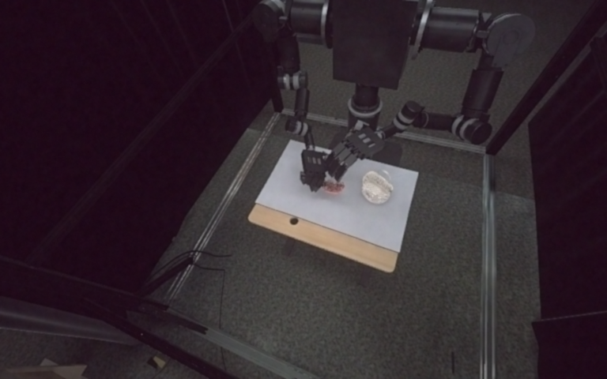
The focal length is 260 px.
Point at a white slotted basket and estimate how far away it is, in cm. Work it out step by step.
Position in the image: (376, 185)
Opposite edges: (361, 186), (392, 186)
Apparent span = 392 - 361 = 31 px
True span ≈ 15.7 cm
Depth = focal length · true span / apparent span = 260 · 15.7 / 31 = 131.7 cm
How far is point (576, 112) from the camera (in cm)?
178.8
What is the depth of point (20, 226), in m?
1.159
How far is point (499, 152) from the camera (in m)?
2.315
